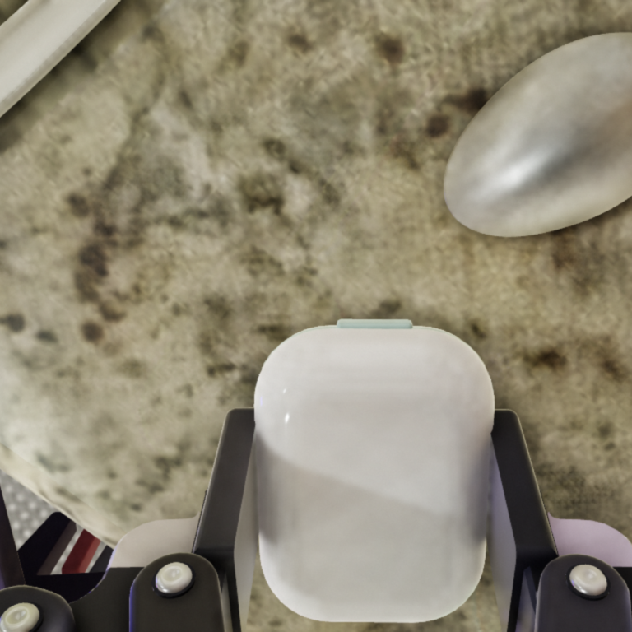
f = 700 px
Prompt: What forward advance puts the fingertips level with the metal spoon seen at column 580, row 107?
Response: 2.2 cm

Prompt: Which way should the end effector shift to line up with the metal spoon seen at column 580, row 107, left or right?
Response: right

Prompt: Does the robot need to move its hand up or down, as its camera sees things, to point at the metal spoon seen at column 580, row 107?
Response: up

